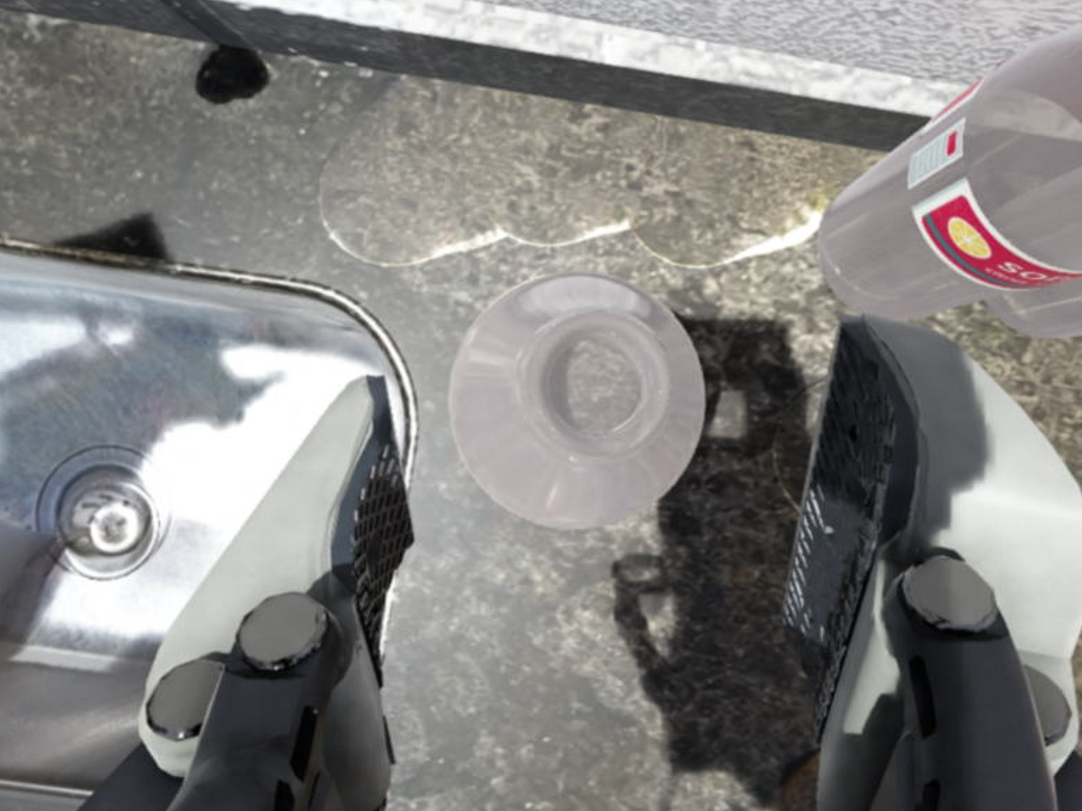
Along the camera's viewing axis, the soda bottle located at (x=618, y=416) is 47.1 cm out.
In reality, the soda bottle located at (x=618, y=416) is 7.5 cm wide.
